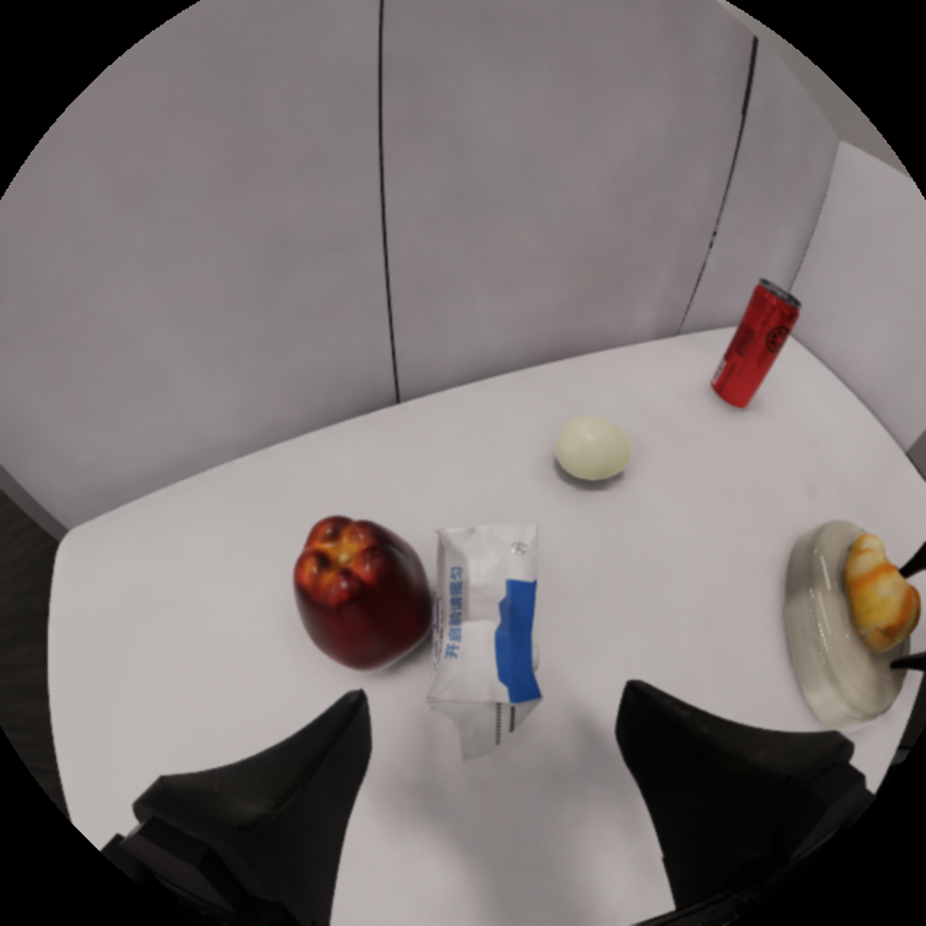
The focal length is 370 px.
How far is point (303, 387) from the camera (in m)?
0.267
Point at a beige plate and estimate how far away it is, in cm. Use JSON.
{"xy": [813, 593], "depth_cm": 17.3}
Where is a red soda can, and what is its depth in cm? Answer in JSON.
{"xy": [753, 339], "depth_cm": 27.9}
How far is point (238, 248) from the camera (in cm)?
16.8
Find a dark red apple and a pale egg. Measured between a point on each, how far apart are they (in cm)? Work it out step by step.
Dark red apple: at (366, 589), depth ≈ 14.0 cm
Pale egg: at (592, 449), depth ≈ 24.0 cm
Difference in the image plane ≈ 14.2 cm
Depth difference = 24.0 - 14.0 = 10.0 cm
Total distance = sqrt(difference in the image plane^2 + depth difference^2) = sqrt(14.2^2 + 10.0^2) = 17.4 cm
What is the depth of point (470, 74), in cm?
13.6
